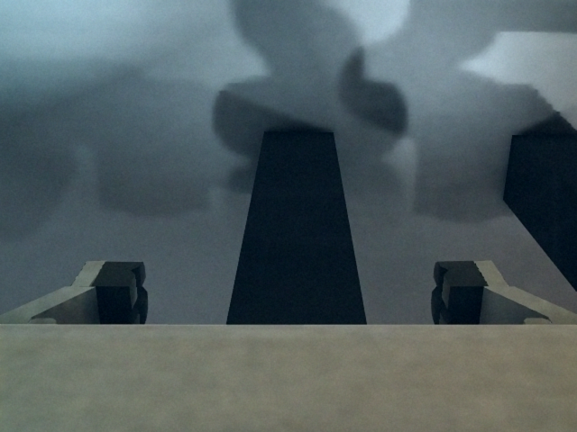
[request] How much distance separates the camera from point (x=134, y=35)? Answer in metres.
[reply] 1.27 m.
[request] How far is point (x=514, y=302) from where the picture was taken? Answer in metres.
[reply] 0.15 m.
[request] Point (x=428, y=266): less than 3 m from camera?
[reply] Yes.
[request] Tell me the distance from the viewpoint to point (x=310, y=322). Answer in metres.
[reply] 0.66 m.
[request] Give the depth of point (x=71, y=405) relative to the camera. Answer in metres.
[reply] 0.10 m.
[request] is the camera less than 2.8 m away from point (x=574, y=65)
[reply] Yes.
